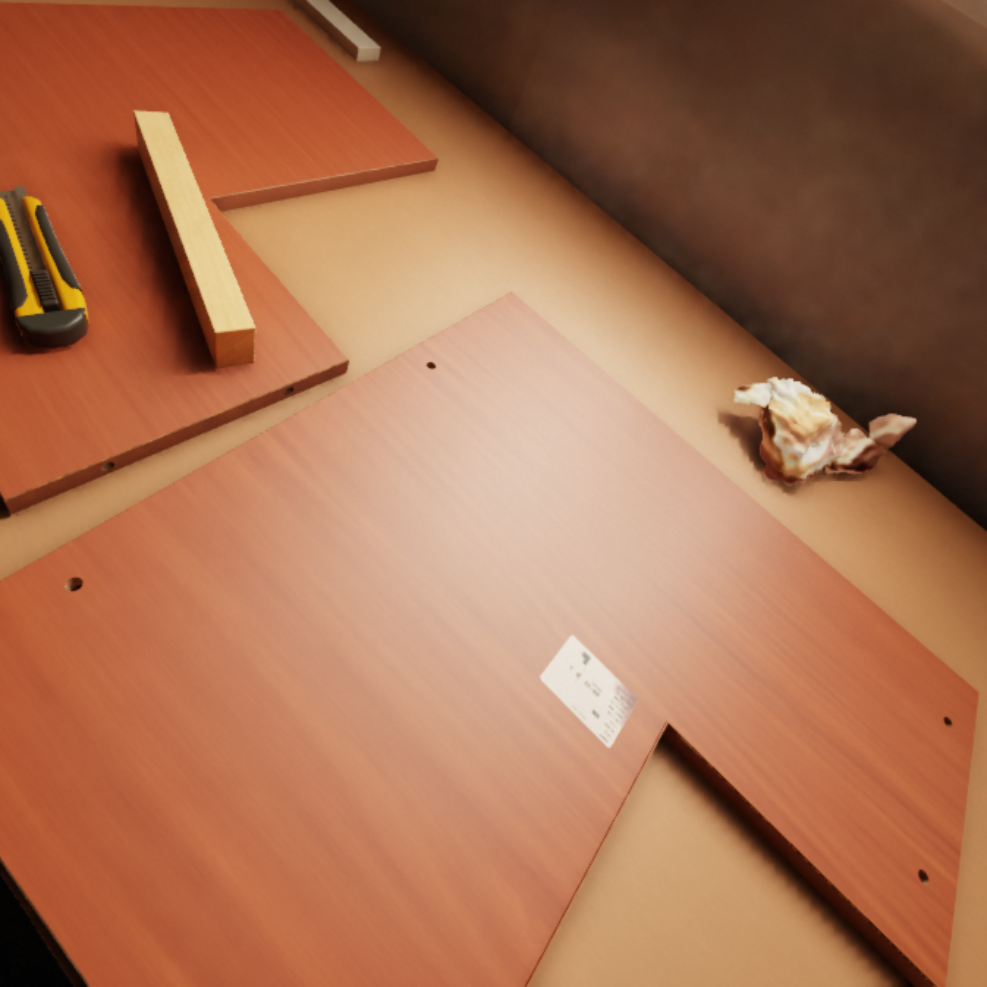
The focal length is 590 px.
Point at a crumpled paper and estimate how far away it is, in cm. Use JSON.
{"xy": [802, 417], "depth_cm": 57.9}
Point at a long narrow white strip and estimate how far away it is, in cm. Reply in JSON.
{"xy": [338, 25], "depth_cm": 81.4}
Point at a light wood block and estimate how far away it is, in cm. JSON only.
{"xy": [169, 176], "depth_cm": 47.4}
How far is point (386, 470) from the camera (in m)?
0.43
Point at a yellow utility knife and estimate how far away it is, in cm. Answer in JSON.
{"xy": [38, 274], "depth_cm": 40.1}
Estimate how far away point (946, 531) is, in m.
0.64
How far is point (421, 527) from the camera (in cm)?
41.2
